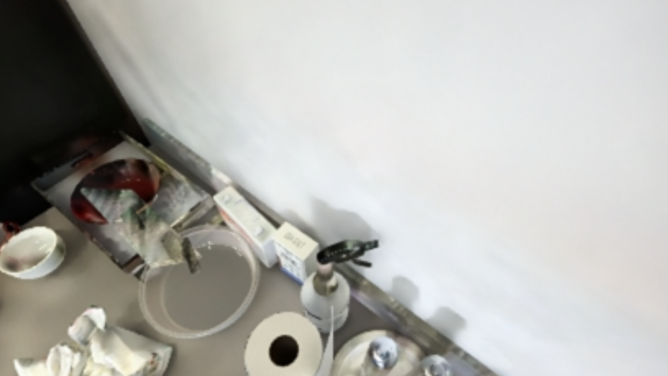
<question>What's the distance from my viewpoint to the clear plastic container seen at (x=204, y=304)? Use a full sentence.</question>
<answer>In this image, the depth of the clear plastic container seen at (x=204, y=304) is roughly 29.1 inches.</answer>
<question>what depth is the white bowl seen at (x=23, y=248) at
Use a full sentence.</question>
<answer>The white bowl seen at (x=23, y=248) appears at a camera distance of 31.8 inches.</answer>
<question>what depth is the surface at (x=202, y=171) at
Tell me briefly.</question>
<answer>The camera depth at the surface at (x=202, y=171) is 36.7 inches.</answer>
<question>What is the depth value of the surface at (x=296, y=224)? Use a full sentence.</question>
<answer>The surface at (x=296, y=224) has a depth from the camera of 30.1 inches.</answer>
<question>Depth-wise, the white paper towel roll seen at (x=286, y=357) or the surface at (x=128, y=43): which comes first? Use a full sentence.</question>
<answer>For the white paper towel roll seen at (x=286, y=357) versus the surface at (x=128, y=43), closer to the camera is the white paper towel roll seen at (x=286, y=357).</answer>
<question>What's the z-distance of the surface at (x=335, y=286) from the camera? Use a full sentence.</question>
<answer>The estimated depth of the surface at (x=335, y=286) from the camera is 23.5 inches.</answer>
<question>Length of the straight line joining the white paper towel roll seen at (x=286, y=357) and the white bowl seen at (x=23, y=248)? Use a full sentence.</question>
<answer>distance from the white paper towel roll seen at (x=286, y=357) to the white bowl seen at (x=23, y=248) is roughly 29.9 inches</answer>
